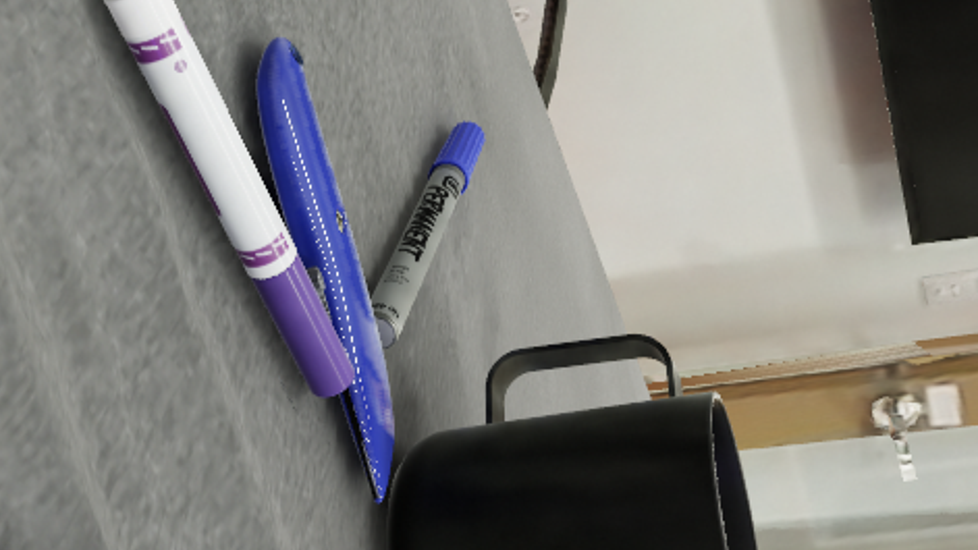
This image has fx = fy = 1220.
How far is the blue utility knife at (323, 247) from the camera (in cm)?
37.1
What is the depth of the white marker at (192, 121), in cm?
31.0
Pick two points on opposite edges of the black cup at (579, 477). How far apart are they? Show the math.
True size: about 12.0 cm
Edges: (395, 477), (743, 477)
Size in the image = 743 - 395 = 348 px
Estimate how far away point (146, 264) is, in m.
0.284
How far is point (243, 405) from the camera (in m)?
0.319
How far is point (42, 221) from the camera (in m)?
0.255
